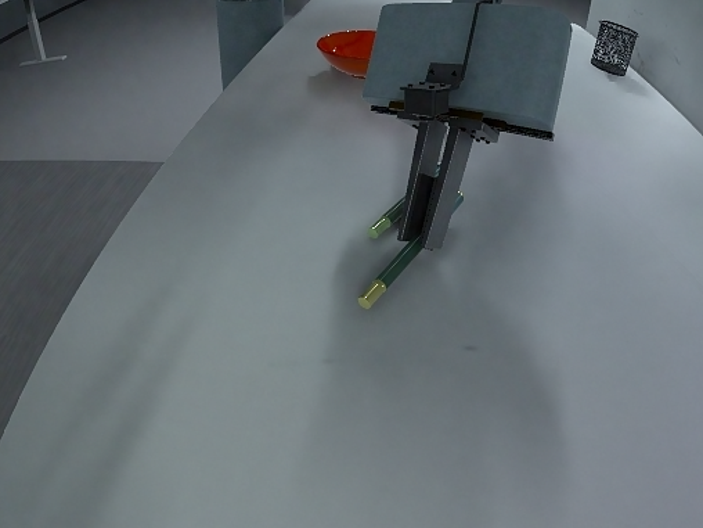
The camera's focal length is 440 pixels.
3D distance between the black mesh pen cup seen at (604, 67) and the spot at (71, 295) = 169.6 centimetres.
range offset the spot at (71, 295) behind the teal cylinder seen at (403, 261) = 100.8 centimetres.
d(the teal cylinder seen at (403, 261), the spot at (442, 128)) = 11.0 centimetres.
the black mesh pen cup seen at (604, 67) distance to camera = 77.3 centimetres.
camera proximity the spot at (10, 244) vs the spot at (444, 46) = The spot at (444, 46).
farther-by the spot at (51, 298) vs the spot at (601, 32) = 58.0 centimetres.
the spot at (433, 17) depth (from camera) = 29.2 centimetres.
